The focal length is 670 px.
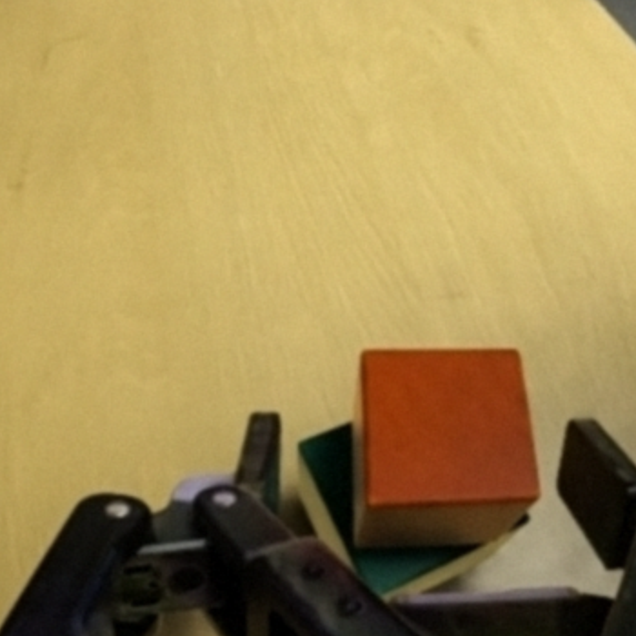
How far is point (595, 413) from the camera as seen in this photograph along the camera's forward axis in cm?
24.6

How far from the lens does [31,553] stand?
0.696 ft

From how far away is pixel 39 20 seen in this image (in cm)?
39.5

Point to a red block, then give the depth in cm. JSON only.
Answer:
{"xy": [478, 469], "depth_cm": 14.0}

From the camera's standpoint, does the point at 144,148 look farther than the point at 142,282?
Yes

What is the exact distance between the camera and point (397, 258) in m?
0.286

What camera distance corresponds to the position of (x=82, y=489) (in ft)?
0.743

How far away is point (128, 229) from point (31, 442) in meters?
0.107

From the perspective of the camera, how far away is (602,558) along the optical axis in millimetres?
133

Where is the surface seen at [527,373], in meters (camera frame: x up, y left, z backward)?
(-0.022, -0.083, -0.256)

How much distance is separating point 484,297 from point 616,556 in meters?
0.160

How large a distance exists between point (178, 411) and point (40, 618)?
16.5 centimetres

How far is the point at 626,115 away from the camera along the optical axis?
34.8 centimetres

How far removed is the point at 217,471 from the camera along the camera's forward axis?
0.762ft

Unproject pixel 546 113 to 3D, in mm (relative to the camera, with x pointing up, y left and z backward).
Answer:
(113, -127, -344)

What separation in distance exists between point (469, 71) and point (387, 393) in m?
0.276

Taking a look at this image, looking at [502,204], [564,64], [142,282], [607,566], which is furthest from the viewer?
[564,64]

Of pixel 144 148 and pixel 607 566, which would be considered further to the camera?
pixel 144 148
